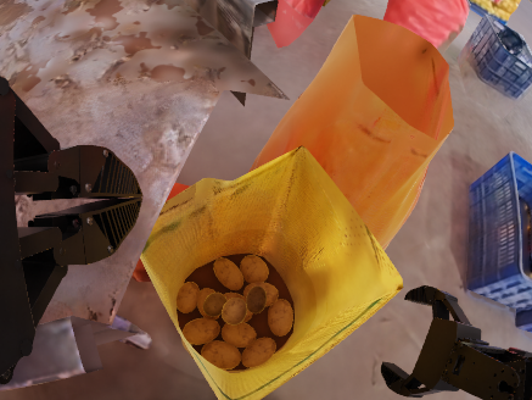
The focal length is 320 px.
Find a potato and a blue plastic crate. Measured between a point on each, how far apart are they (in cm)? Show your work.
Potato: at (238, 312), depth ~ 44.6 cm
Blue plastic crate: at (509, 245), depth ~ 78.6 cm
Gap in the image plane ~ 87.1 cm
Depth gap = 78.6 - 44.6 = 34.0 cm
Straight-line distance = sqrt(gap in the image plane**2 + depth gap**2) = sqrt(87.1**2 + 34.0**2) = 93.5 cm
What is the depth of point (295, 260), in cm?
51.9
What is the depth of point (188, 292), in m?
0.571
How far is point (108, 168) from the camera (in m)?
0.140
